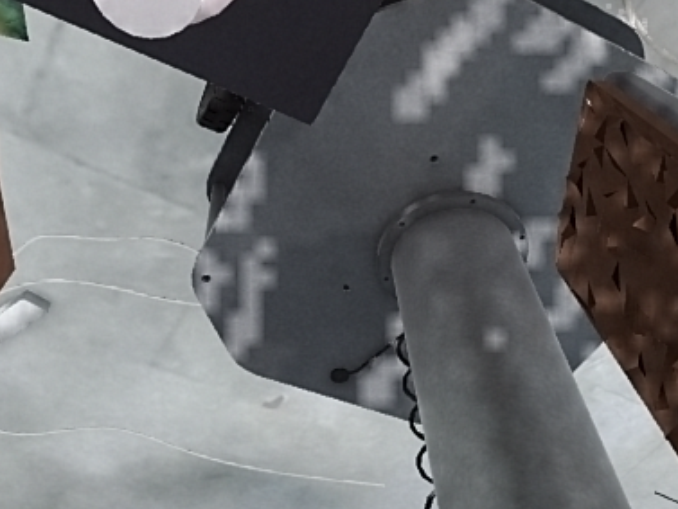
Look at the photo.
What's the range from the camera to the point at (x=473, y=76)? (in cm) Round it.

76

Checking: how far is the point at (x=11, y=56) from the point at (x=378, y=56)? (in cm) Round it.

67

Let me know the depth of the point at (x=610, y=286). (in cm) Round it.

8

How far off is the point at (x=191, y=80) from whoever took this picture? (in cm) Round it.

113

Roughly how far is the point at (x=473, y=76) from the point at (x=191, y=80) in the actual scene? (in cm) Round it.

54

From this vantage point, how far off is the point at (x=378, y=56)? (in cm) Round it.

74

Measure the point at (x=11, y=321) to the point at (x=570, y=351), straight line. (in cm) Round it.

103

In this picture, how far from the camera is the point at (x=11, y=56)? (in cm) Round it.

108

